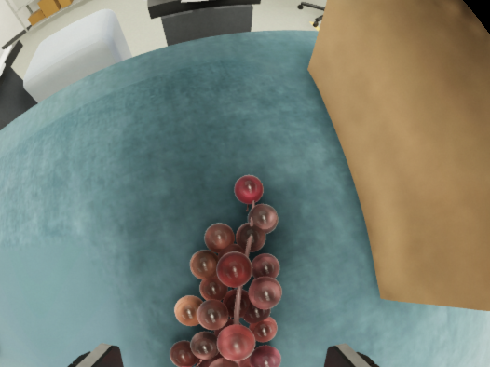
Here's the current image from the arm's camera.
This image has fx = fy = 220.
**sideways move needed to align with the grapes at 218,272?**
0.3 cm to the left, approximately.

**sideways move needed to align with pixel 258,351?**
2.1 cm to the right, approximately.

**sideways move needed to align with pixel 431,303?**
12.5 cm to the right, approximately.

**sideways move needed to align with pixel 331,117?**
9.8 cm to the right, approximately.

**Measured only along the gripper's pointing direction, how far away from the fingertips is the grapes?**
Roughly 3.6 cm ahead of the tips.

**tcp to pixel 431,303 along the approach axis, how far**
About 0.5 cm, forward only.

**Along the direction of approach, how far does pixel 331,117 lie ahead of the tips?**
Around 9.0 cm forward.

